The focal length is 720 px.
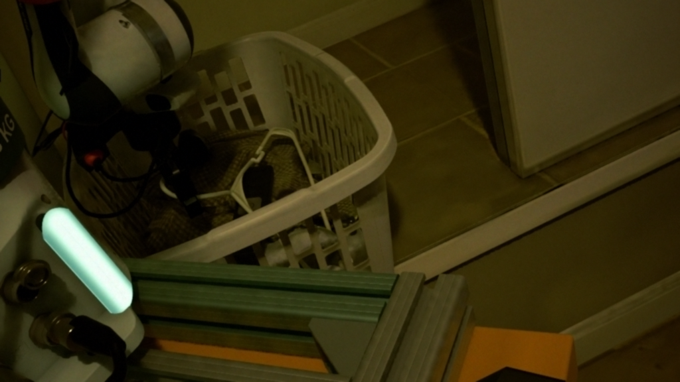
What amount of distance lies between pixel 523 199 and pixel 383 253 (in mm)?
286

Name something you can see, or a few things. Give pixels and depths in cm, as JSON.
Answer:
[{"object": "white laundry basket", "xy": [373, 251], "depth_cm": 91.0}, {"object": "white plastic clothes hanger", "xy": [238, 191], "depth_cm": 106.5}]

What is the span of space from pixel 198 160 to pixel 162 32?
427 mm

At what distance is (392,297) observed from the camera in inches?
15.19

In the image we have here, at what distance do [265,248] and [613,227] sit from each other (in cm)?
57.8

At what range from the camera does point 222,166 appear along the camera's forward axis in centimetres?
121.4

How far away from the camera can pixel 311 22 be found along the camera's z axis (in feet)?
5.749

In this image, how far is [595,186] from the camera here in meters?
1.108

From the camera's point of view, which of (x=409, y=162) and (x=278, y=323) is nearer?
(x=278, y=323)

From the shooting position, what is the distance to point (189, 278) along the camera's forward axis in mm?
454

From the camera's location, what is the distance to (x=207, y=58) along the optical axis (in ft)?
4.115

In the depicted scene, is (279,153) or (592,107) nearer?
(592,107)

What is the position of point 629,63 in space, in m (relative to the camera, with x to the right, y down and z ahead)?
(0.443, -0.195, 1.095)

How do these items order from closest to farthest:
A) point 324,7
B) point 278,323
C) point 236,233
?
1. point 278,323
2. point 236,233
3. point 324,7

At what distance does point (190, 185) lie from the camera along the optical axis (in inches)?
37.66

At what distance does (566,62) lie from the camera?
105.1 centimetres

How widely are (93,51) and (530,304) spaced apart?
80.1 centimetres

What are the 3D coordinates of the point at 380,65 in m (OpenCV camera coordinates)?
(0.091, -0.283, 1.615)
